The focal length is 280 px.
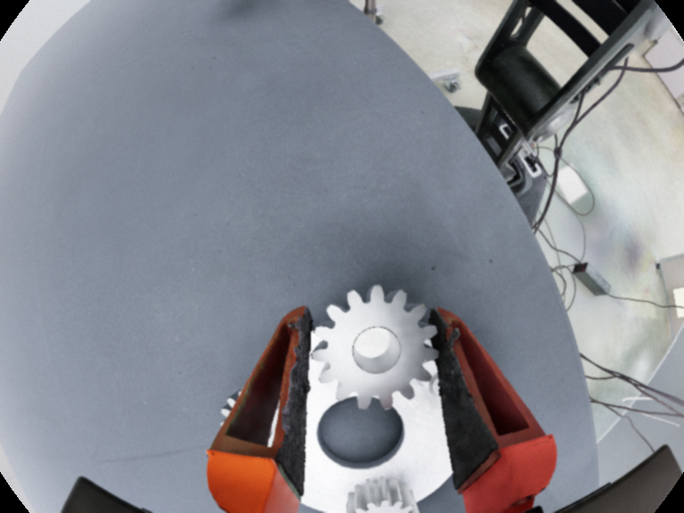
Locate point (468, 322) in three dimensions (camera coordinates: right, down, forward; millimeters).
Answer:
(76, 40, 153)

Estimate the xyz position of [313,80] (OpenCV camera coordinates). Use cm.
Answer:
(-2.2, -13.7, 18.7)

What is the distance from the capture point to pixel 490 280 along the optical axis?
15.6 centimetres

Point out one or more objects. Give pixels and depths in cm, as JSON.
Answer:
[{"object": "silver gear", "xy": [393, 378], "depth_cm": 8.3}, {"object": "charger", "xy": [592, 283], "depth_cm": 93.0}]

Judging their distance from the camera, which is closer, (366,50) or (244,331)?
(244,331)

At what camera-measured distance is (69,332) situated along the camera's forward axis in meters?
0.163

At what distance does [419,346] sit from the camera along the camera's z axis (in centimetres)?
8.4

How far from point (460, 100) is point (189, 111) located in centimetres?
140.2

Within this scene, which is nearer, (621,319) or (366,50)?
(366,50)

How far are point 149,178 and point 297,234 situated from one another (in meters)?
0.139

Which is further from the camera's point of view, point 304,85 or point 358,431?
point 304,85

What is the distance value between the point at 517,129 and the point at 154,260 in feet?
1.972

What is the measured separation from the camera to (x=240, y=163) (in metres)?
0.177

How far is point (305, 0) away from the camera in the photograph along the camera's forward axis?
0.696 ft

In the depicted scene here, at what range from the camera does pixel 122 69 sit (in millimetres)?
216

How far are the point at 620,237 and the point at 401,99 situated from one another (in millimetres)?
1750

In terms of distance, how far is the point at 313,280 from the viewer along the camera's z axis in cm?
16.1

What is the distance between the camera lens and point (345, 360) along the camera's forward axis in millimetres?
85
